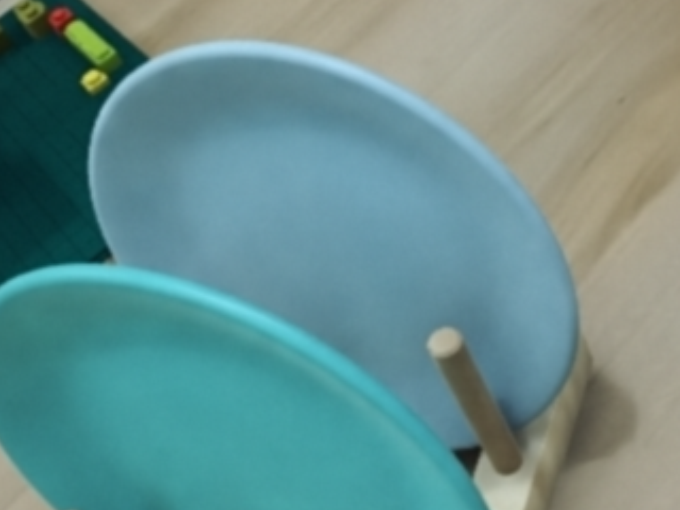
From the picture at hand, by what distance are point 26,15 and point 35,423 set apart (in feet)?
0.864

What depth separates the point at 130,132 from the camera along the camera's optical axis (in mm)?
259

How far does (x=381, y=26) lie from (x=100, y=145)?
0.177 metres

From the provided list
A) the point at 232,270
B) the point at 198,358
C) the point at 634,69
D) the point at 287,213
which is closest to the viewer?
the point at 198,358

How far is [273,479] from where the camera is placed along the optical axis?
23.9 centimetres

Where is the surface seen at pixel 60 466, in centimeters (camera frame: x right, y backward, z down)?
(-6.0, -26.4, 4.6)

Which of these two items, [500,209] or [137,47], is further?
[137,47]

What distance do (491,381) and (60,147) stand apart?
222mm

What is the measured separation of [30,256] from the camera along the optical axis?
402 millimetres

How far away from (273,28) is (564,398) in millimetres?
209

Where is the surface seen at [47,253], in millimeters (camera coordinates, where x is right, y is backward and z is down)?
(-94, -399, 0)

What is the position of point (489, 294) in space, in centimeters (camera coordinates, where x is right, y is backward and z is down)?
(3.2, -25.3, 0.8)

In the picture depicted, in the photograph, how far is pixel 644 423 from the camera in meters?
0.285

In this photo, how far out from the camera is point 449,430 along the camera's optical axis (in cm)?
28.1

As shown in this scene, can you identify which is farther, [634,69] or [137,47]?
[137,47]

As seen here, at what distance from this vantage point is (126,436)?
252 millimetres

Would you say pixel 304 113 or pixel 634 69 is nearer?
pixel 304 113

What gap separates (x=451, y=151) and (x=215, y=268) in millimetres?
85

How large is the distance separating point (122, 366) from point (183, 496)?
1.60 inches

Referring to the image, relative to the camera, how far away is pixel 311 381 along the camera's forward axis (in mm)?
209

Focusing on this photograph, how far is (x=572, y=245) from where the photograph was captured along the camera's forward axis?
32.7 centimetres

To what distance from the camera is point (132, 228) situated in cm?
28.2

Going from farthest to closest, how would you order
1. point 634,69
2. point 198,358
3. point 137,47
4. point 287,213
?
point 137,47, point 634,69, point 287,213, point 198,358
